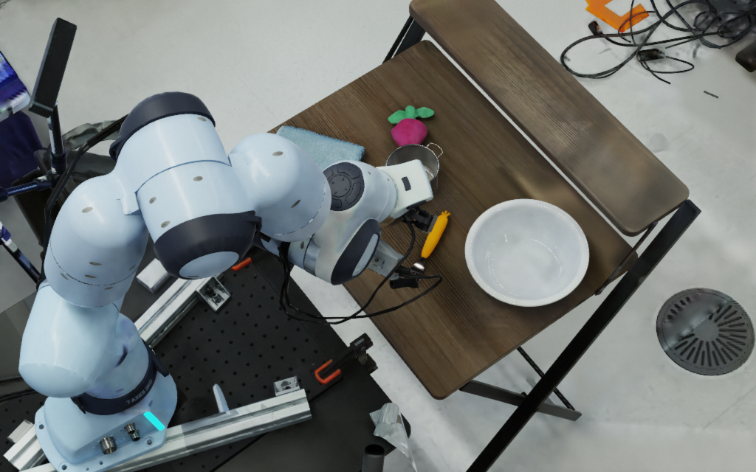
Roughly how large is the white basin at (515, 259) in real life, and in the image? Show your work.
Real size: about 20.9 cm
Edge pixels: (465, 252), (588, 252)
Apparent size = 588 - 465 = 123 px
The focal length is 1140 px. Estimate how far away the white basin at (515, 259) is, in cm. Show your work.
Depth = focal length * real size / apparent size = 1140 * 20.9 / 123 = 193.7 cm
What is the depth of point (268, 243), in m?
1.638
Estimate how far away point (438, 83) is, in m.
2.202
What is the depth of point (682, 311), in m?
2.706
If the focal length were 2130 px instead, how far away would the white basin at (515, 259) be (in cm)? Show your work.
Depth = focal length * real size / apparent size = 2130 * 20.9 / 123 = 361.9 cm
